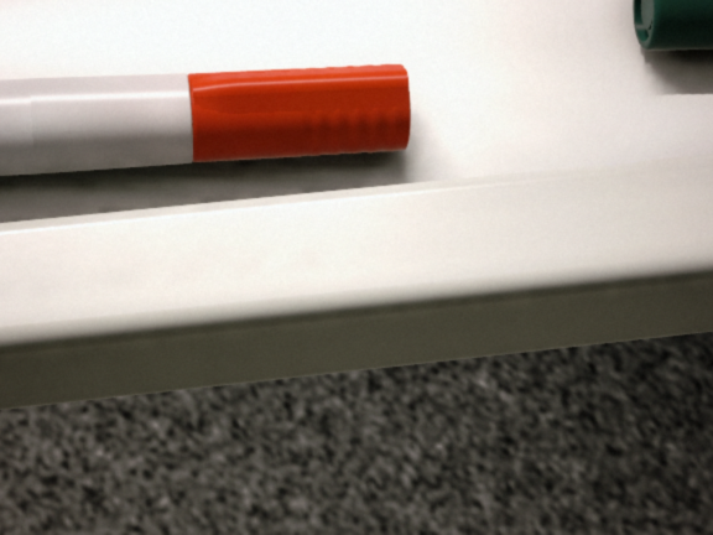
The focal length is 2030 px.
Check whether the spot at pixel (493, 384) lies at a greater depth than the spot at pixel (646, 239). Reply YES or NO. YES
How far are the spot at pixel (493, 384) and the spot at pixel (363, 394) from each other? ~7.3 centimetres
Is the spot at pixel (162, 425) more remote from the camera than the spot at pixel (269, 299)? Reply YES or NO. YES
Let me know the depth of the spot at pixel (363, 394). ~111.6 centimetres
